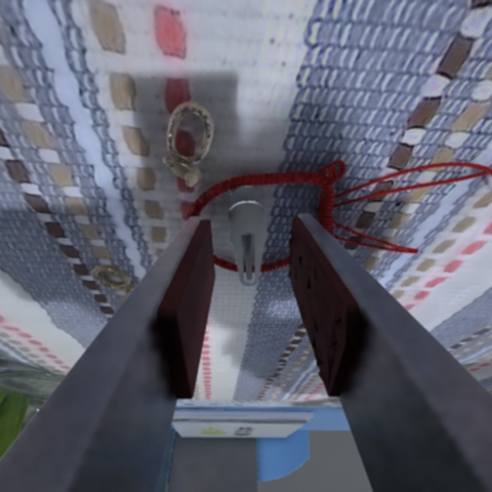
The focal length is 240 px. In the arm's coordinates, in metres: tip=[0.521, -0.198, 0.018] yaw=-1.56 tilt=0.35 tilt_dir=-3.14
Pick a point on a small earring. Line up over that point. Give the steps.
Small earring: pixel (185, 166)
Where the gripper would land: (249, 219)
Error right in the image ≈ -0.020 m
Error up in the image ≈ 0.021 m
Image right, in the arm's axes = (cos(yaw), sin(yaw)) = (cos(-1.56), sin(-1.56)) = (0.011, -1.000)
Image up, in the arm's axes = (-sin(yaw), cos(yaw)) = (1.000, 0.011)
Move = error right * image right + error up * image up = -0.020 * (0.011, -1.000) + 0.021 * (1.000, 0.011) = (0.021, 0.020) m
Target = tip + move = (0.521, -0.198) + (0.021, 0.020) = (0.542, -0.178) m
Distance to move = sqrt(0.021^2 + 0.020^2) = 0.029 m
Lined up before the move (within 0.02 m)? 0.029 >= 0.02, so no
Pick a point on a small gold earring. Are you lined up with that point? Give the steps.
Small gold earring: pixel (107, 267)
Where the gripper would land: (249, 219)
Error right in the image ≈ -0.067 m
Error up in the image ≈ -0.029 m
Image right, in the arm's axes = (cos(yaw), sin(yaw)) = (cos(-1.56), sin(-1.56)) = (0.011, -1.000)
Image up, in the arm's axes = (-sin(yaw), cos(yaw)) = (1.000, 0.011)
Move = error right * image right + error up * image up = -0.067 * (0.011, -1.000) + (-0.029) * (1.000, 0.011) = (-0.030, 0.067) m
Target = tip + move = (0.521, -0.198) + (-0.030, 0.067) = (0.491, -0.131) m
Distance to move = sqrt((-0.030)^2 + 0.067^2) = 0.073 m
Lined up (within 0.02 m)? 0.073 >= 0.02, so no
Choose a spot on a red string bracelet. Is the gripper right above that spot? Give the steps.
Red string bracelet: pixel (325, 193)
Where the gripper would land: (249, 219)
Error right in the image ≈ 0.026 m
Error up in the image ≈ 0.010 m
Image right, in the arm's axes = (cos(yaw), sin(yaw)) = (cos(-1.56), sin(-1.56)) = (0.011, -1.000)
Image up, in the arm's axes = (-sin(yaw), cos(yaw)) = (1.000, 0.011)
Move = error right * image right + error up * image up = 0.026 * (0.011, -1.000) + 0.010 * (1.000, 0.011) = (0.010, -0.026) m
Target = tip + move = (0.521, -0.198) + (0.010, -0.026) = (0.531, -0.224) m
Distance to move = sqrt(0.010^2 + (-0.026)^2) = 0.028 m
Lined up (within 0.02 m)? 0.028 >= 0.02, so no
